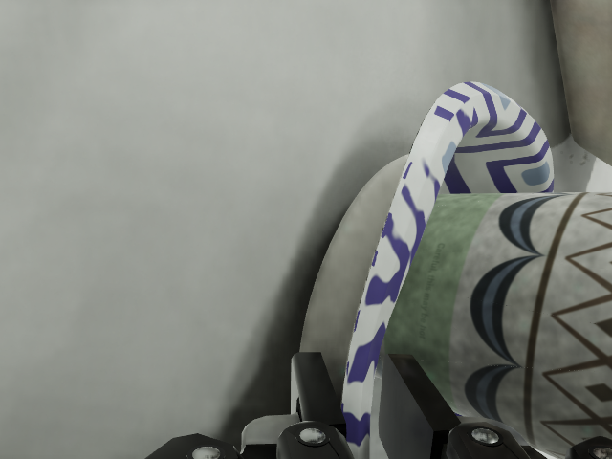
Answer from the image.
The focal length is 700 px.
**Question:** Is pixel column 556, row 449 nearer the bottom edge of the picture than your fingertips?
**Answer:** Yes.

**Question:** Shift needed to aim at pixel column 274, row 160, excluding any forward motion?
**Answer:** Approximately 1.7 centimeters left and 5.3 centimeters up.

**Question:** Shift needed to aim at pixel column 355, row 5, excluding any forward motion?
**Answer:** Approximately 0.6 centimeters right and 9.1 centimeters up.

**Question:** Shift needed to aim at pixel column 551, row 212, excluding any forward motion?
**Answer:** Approximately 5.0 centimeters right and 4.0 centimeters up.

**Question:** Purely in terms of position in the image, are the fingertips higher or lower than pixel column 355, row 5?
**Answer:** The fingertips are lower in the image.

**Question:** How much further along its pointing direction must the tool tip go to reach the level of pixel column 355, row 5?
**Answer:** Roughly 3.9 centimeters ahead of the tips.

